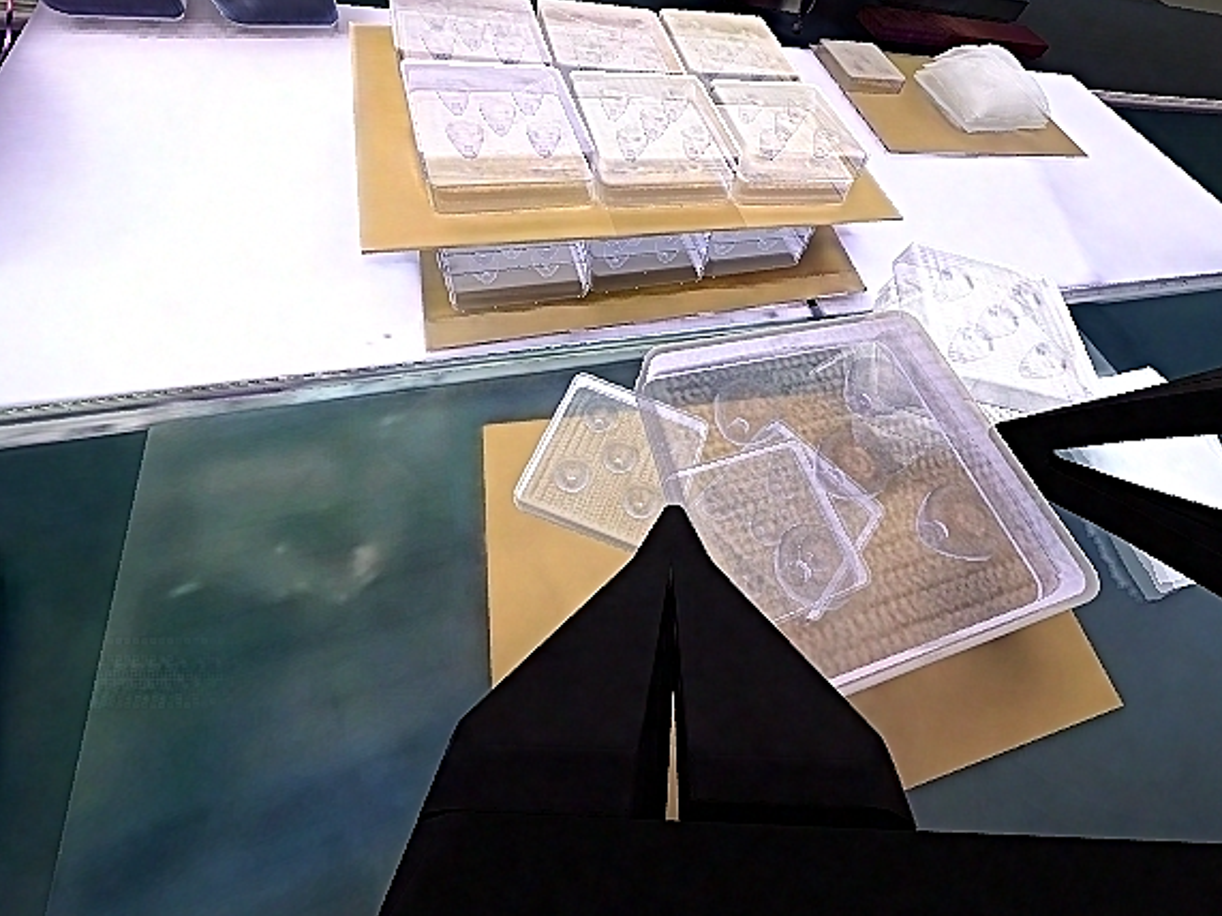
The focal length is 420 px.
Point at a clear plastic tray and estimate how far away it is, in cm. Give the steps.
Location: (895, 546)
Endpoints: (738, 334), (962, 650)
Span in the image = √((962 - 738)² + (650 - 334)²) = 387 px
Real span ≈ 10.0 cm
Distance = focal length × real span / span in the image = 420 × 10.0 / 387 = 10.9 cm
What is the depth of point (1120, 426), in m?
0.108
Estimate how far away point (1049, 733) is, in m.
0.263
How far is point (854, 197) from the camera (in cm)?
35.3
